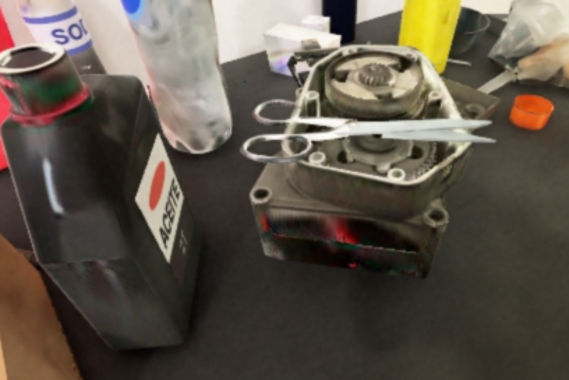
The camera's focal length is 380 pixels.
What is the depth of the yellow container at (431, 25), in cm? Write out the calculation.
Actual size ≈ 8.1 cm
Endpoints: (401, 17), (454, 31)
Apparent size = √((454 - 401)² + (31 - 17)²) = 55 px
Depth = focal length · actual size / apparent size = 380 · 8.1 / 55 = 56.0 cm
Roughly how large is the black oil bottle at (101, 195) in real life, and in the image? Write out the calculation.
Actual size ≈ 21.5 cm
Endpoints: (51, 43), (152, 346)
Apparent size = √((152 - 51)² + (346 - 43)²) = 319 px
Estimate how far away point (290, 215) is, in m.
0.271
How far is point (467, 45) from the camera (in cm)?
65.7
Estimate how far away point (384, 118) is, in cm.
31.6
